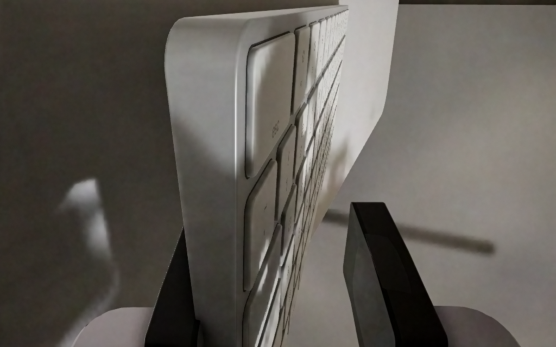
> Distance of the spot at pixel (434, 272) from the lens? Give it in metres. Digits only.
1.008
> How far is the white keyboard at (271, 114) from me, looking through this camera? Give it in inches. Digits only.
2.0
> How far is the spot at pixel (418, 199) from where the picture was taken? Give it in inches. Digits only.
36.8
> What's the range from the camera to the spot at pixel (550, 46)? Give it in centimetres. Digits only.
69.6
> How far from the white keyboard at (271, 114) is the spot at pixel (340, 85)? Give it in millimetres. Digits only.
307
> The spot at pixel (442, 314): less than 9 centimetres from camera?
yes
